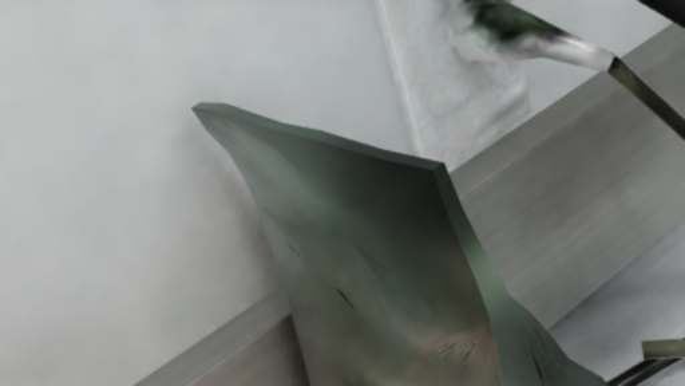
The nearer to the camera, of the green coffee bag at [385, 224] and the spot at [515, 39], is the green coffee bag at [385, 224].
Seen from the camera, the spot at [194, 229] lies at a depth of 0.25 meters.
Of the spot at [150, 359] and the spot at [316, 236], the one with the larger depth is the spot at [150, 359].
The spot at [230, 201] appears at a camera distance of 0.25 meters.
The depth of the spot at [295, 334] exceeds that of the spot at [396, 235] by 0.10 meters.
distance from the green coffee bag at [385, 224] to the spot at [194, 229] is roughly 0.10 meters
